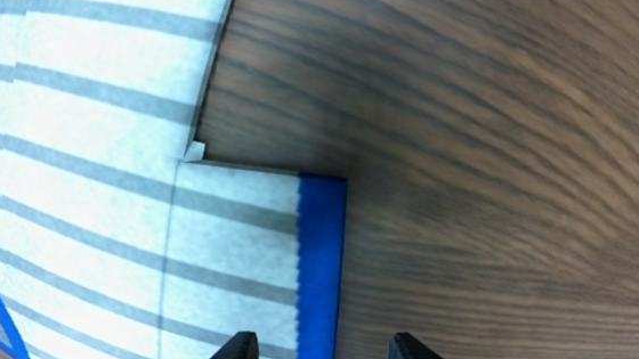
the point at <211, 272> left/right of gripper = Left
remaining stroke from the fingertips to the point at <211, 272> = 0.03 m
